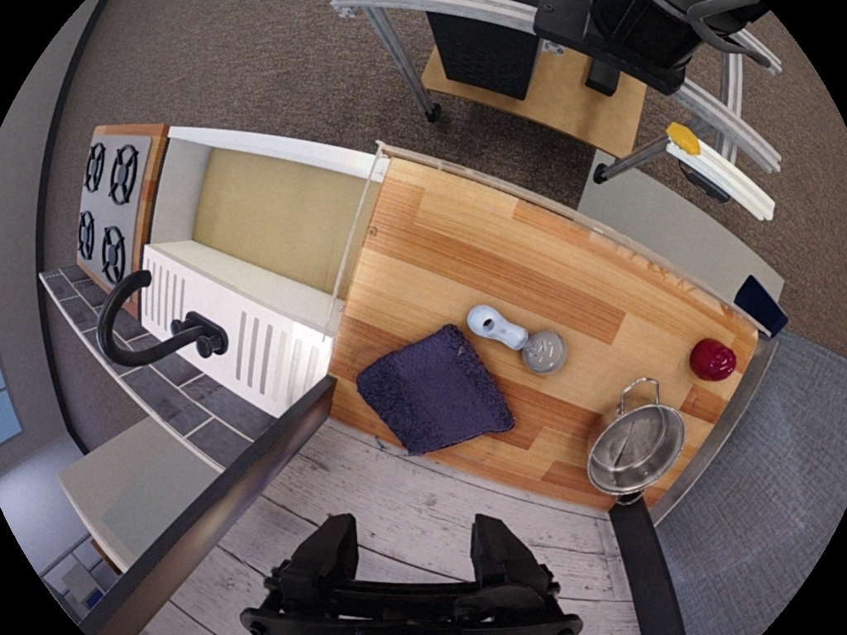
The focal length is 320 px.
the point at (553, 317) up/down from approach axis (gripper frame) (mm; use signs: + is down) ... -113
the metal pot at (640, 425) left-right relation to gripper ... right
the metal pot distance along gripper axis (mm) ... 120
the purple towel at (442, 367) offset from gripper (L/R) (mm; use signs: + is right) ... 19
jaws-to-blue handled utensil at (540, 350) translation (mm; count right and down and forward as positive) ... (90, -87, 96)
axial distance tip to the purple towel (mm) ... 124
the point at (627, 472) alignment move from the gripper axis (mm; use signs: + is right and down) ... (205, 37)
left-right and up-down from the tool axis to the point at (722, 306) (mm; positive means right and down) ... (272, -118)
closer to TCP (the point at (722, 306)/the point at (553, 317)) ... point at (553, 317)
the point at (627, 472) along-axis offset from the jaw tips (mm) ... 134
